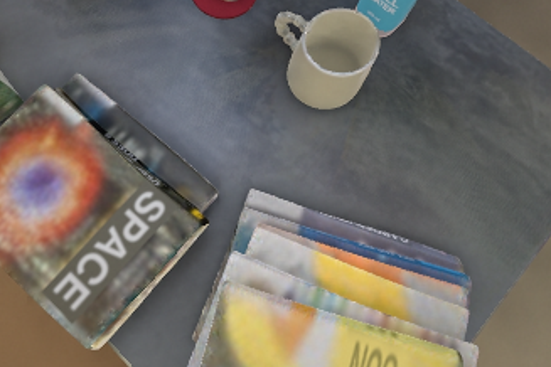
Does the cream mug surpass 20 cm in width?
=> No.
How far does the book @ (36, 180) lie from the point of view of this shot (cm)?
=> Somewhere near 48.6 cm.
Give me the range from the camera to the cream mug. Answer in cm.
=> Around 55.2 cm.
